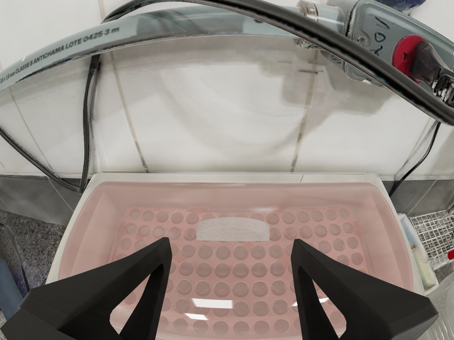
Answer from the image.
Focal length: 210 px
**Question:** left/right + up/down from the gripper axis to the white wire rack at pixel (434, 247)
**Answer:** Right 35.6 cm; down 12.9 cm

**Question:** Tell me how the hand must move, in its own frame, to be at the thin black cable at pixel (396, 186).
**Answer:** Right 21.8 cm; down 2.0 cm; forward 12.2 cm

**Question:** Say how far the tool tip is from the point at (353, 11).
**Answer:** About 14.4 cm

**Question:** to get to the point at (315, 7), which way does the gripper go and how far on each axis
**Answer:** Right 4.6 cm; up 13.1 cm; forward 2.9 cm

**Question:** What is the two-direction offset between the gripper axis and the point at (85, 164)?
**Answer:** Left 15.0 cm; up 1.7 cm

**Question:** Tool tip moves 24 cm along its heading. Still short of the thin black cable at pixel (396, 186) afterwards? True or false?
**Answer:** False

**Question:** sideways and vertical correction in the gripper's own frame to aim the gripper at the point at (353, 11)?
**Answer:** Right 6.3 cm; up 12.8 cm

